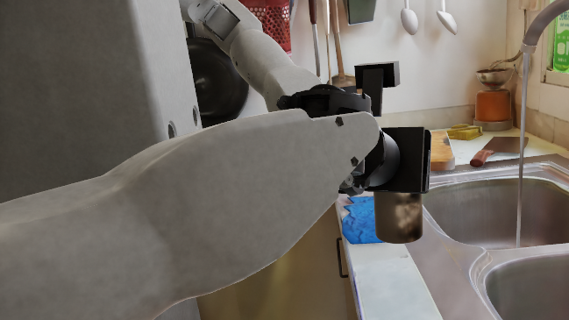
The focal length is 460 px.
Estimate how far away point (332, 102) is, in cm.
33.8
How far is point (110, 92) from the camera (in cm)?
46.8
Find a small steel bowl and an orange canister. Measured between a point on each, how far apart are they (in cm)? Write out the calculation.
Small steel bowl: at (491, 76), depth ≈ 134.3 cm
Orange canister: at (499, 108), depth ≈ 135.6 cm
Offset in the image plane ≈ 9.3 cm
Depth offset = 135.6 - 134.3 = 1.3 cm
Distance = √(offset in the image plane² + depth offset²) = √(9.3² + 1.3²) = 9.4 cm
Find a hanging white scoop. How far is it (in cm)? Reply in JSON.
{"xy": [448, 23], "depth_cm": 133.2}
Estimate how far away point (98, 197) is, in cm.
23.7
